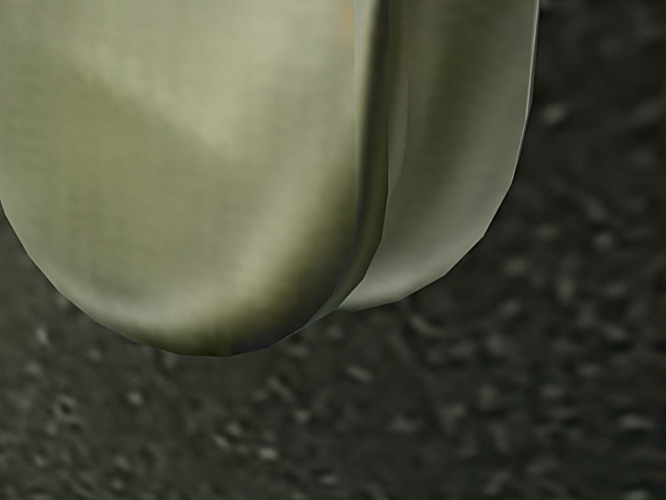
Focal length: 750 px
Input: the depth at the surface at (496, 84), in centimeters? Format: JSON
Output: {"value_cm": 13.2}
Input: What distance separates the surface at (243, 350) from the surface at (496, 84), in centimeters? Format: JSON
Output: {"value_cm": 6.3}
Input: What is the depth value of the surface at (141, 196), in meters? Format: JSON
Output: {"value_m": 0.115}
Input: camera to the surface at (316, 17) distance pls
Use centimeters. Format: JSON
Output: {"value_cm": 9.5}
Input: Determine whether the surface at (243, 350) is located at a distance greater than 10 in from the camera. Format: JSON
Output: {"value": false}
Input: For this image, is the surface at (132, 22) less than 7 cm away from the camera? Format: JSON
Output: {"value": false}
